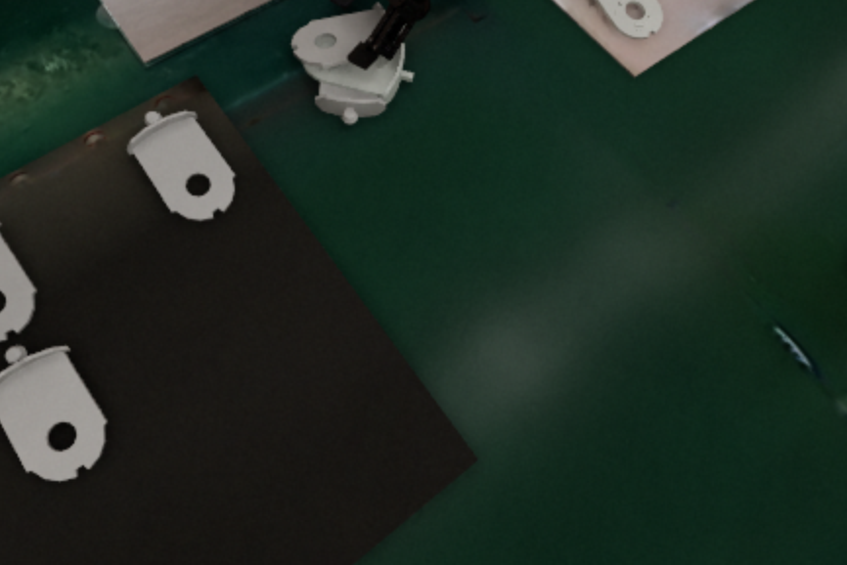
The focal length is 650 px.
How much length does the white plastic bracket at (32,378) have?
9.4cm
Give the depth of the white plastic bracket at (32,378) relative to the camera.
44.5cm
